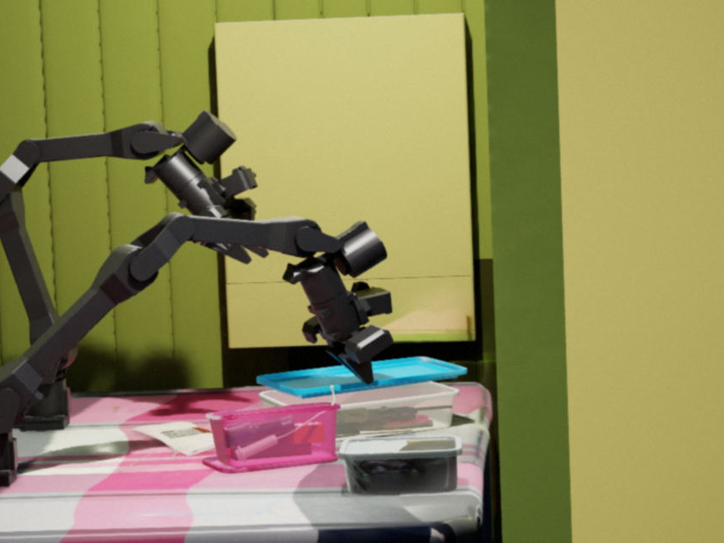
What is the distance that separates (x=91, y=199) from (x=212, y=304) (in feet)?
0.906

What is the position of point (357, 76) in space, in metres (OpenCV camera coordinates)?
(-0.007, -0.326, 4.305)

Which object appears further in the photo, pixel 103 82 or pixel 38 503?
pixel 103 82

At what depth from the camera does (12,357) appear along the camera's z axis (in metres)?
4.476

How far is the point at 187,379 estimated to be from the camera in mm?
4465

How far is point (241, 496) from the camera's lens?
343.5cm

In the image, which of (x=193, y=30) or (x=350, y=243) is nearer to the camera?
(x=350, y=243)

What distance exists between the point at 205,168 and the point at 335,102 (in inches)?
10.71

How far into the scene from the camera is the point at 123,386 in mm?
4473

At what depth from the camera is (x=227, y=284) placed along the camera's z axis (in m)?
4.356

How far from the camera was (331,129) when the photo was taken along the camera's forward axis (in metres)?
4.317

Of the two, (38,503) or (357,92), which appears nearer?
(38,503)

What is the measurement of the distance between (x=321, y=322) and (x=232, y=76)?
0.700 m

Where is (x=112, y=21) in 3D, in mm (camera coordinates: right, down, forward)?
(-427, -428, 4403)

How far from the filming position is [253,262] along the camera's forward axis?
14.265ft

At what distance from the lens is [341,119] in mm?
4314

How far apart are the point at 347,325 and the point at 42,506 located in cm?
57.6
